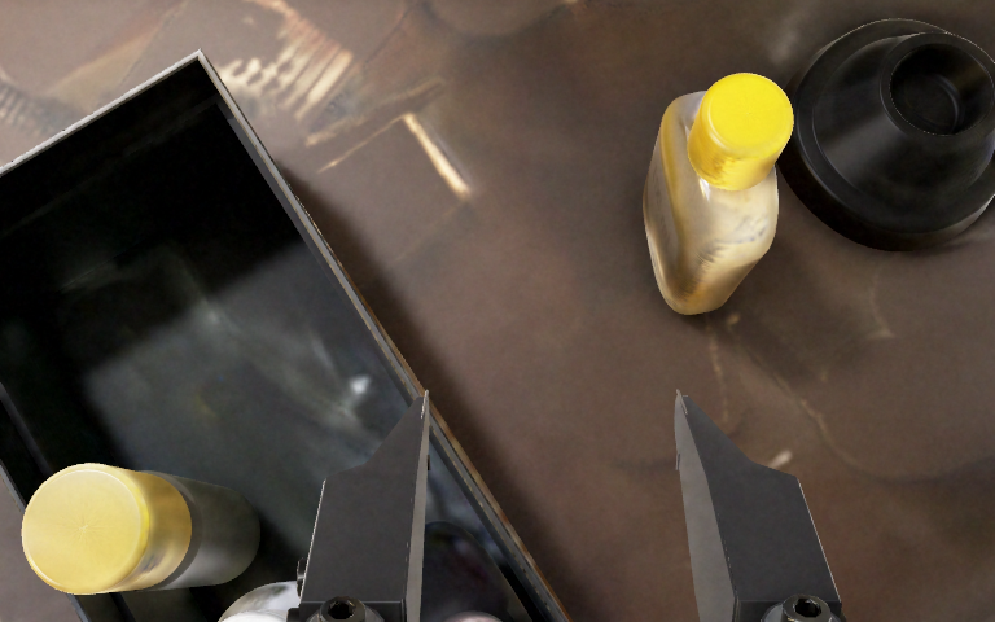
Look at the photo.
1. What's the approach-axis offset to the yellow capped bottle located at (680, 213) from the fingertips? A rough figure will do.
0.14 m.
2. Camera frame question: should the TCP go up or down to point at pixel (22, 477)?
Down.
3. For the yellow capped bottle located at (680, 213), what's the left/right correction for the gripper? A rough figure will do.
Right: 0.04 m.
4. State the distance between the gripper fingertips and pixel (855, 180). A rough figure will do.
0.23 m.
